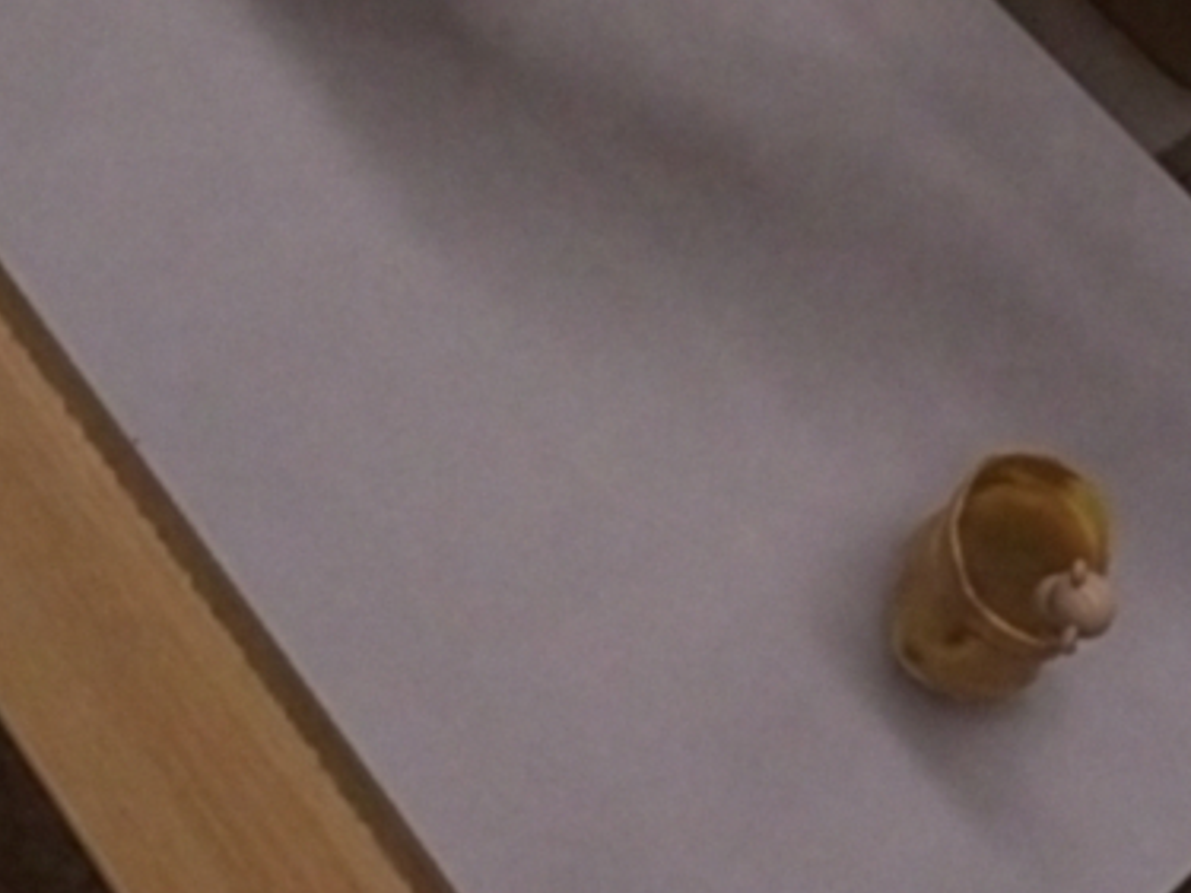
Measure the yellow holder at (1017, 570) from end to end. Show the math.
True span ≈ 10.6 cm
Opposite edges: (914, 673), (1098, 489)
Apparent span = √((1098 - 914)² + (673 - 489)²) = 260 px
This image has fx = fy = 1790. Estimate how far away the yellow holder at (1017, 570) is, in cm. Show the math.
Depth = focal length · true span / apparent span = 1790 · 10.6 / 260 = 73.0 cm
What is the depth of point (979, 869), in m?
0.713
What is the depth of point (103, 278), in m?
0.770
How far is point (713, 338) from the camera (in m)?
0.810
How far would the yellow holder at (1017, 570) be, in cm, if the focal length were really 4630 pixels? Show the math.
Depth = focal length · true span / apparent span = 4630 · 10.6 / 260 = 188.8 cm
